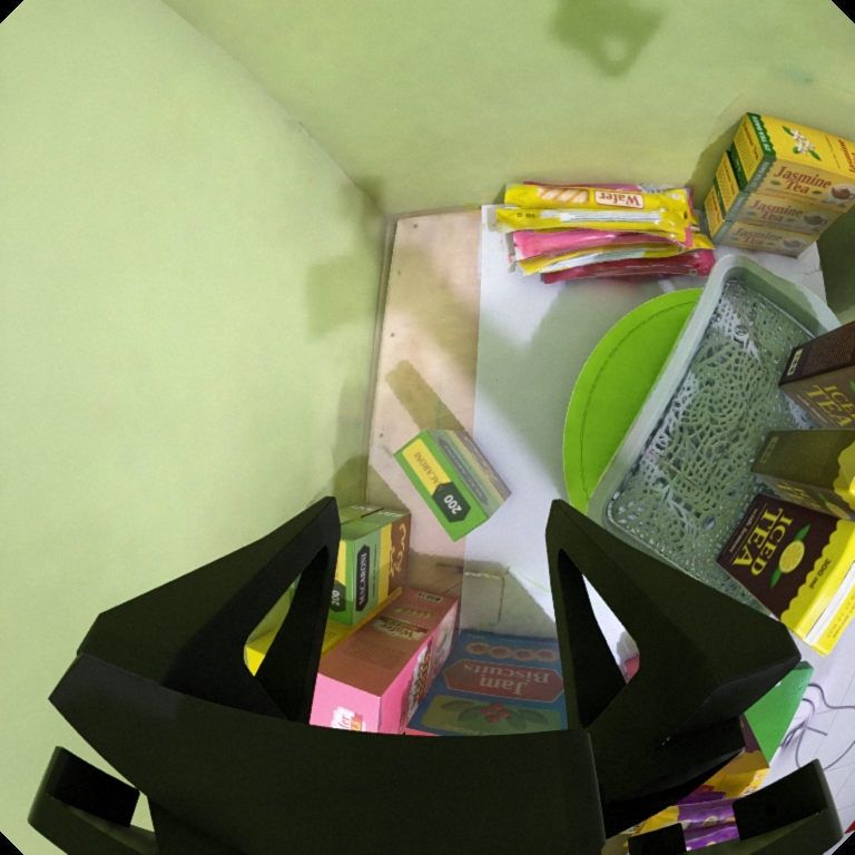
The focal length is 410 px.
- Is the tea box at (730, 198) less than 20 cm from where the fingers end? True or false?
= False
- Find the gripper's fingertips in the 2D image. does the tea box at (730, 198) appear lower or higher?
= Higher
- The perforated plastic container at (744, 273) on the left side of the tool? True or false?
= False
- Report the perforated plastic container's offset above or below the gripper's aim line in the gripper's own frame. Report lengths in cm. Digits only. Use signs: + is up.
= 7.1
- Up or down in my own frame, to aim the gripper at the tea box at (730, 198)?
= up
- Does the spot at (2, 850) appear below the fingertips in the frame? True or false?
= True
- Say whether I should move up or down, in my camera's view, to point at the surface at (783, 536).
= down
